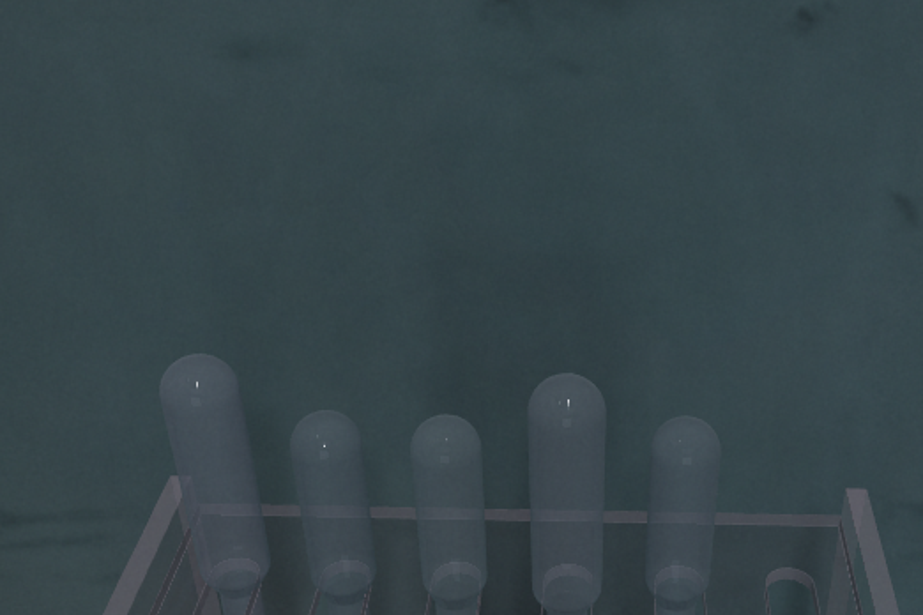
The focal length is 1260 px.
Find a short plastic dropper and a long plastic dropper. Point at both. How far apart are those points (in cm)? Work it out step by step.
Short plastic dropper: pixel (450, 501), depth ≈ 24.0 cm
Long plastic dropper: pixel (241, 543), depth ≈ 25.1 cm
Offset in the image plane ≈ 4.4 cm
Depth offset = 25.1 - 24.0 = 1.1 cm
Straight-line distance = sqrt(offset in the image plane^2 + depth offset^2) = sqrt(4.4^2 + 1.1^2) = 4.5 cm
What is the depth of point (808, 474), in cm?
31.3
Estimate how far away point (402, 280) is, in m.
0.276
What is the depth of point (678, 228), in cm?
27.1
